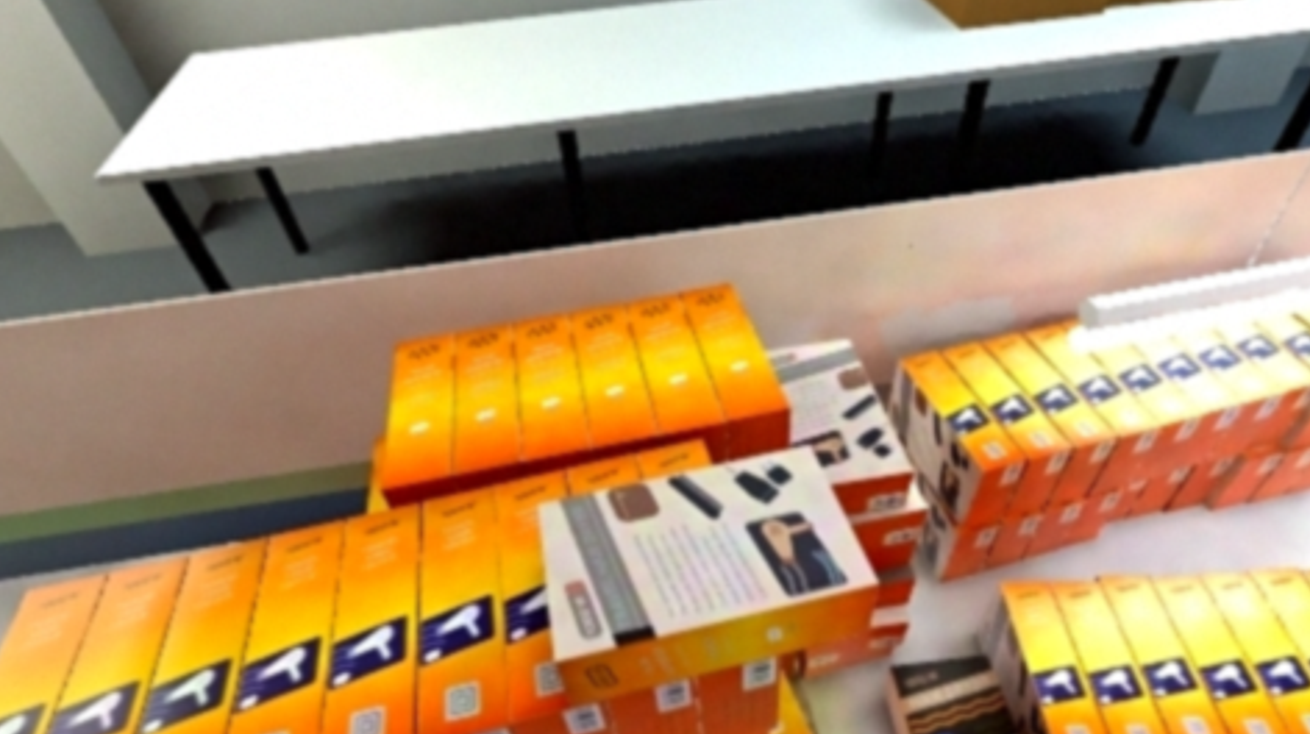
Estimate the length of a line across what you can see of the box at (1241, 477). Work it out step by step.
Real span: about 11.7 cm
Edges: (1214, 511), (1269, 445)
Apparent span = sqrt((1269 - 1214)^2 + (511 - 445)^2) = 86 px
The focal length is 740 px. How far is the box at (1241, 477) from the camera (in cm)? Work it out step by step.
Depth = focal length * real span / apparent span = 740 * 11.7 / 86 = 100.7 cm
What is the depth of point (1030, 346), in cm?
93.5
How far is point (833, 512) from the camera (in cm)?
45.8
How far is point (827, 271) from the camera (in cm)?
95.0
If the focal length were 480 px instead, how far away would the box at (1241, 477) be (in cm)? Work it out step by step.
Depth = focal length * real span / apparent span = 480 * 11.7 / 86 = 65.3 cm
